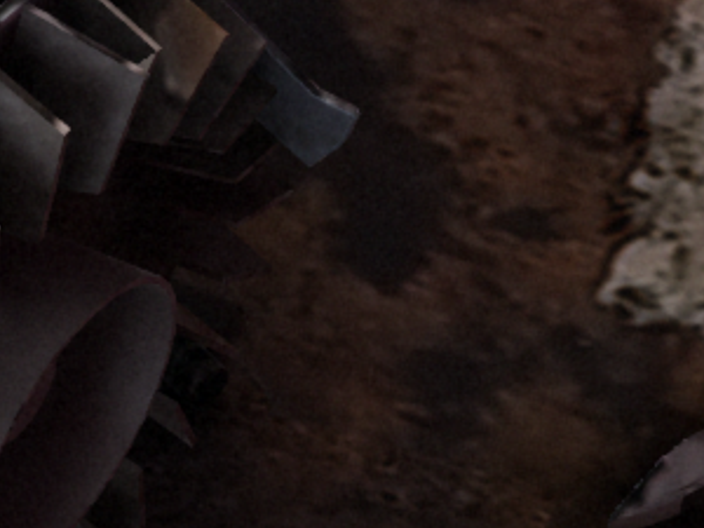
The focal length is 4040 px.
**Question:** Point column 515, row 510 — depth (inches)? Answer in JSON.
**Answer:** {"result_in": 33.8}

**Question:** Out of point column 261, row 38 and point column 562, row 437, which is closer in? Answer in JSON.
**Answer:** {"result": "point column 261, row 38"}

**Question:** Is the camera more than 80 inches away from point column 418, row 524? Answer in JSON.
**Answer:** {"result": false}

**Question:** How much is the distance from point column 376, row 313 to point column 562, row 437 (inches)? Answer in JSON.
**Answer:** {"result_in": 2.0}

